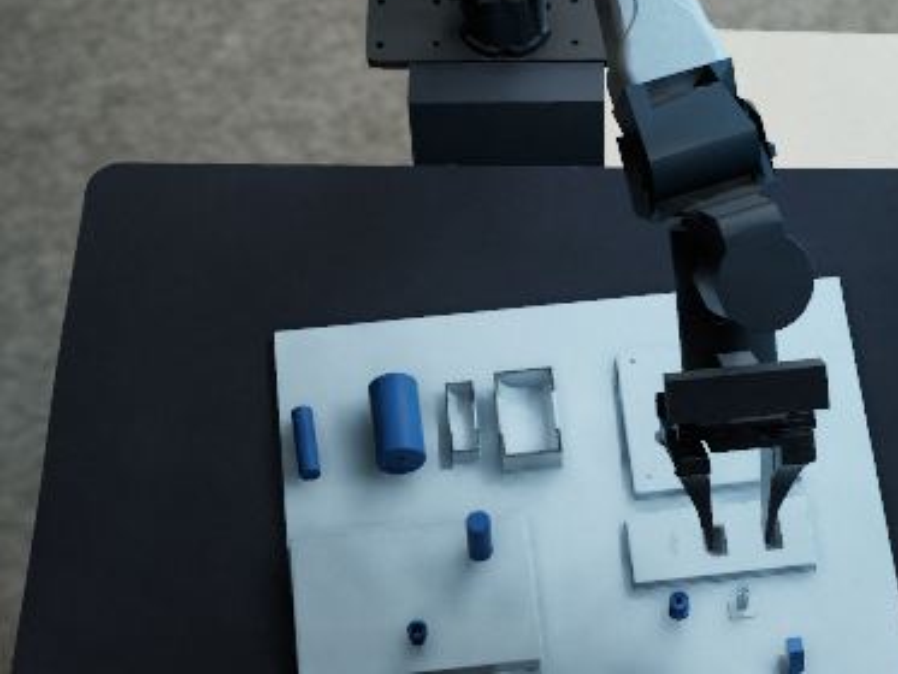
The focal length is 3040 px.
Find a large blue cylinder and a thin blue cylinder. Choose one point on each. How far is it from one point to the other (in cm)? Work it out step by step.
Large blue cylinder: at (398, 420), depth ~ 196.4 cm
Thin blue cylinder: at (304, 436), depth ~ 197.5 cm
Offset in the image plane ~ 6.3 cm
Depth offset = 197.5 - 196.4 = 1.1 cm
Total distance = sqrt(offset in the image plane**2 + depth offset**2) = sqrt(6.3**2 + 1.1**2) = 6.4 cm
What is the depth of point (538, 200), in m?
2.116
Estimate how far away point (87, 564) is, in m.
1.938
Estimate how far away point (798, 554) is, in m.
1.946
